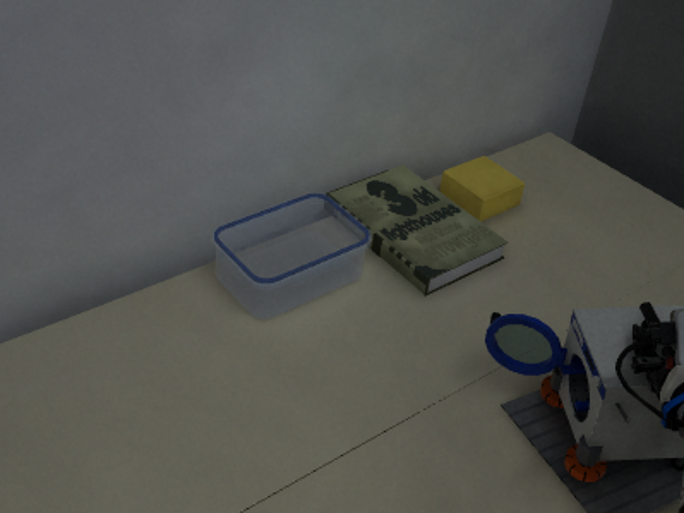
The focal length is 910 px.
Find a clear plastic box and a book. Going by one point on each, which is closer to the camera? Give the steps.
Clear plastic box: at (275, 304), depth ~ 125.0 cm
Book: at (429, 232), depth ~ 139.4 cm
Comparison: 125.0 < 139.4
Closer: clear plastic box
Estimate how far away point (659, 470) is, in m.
1.082
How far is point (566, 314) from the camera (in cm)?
131.2
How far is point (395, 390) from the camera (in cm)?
117.0
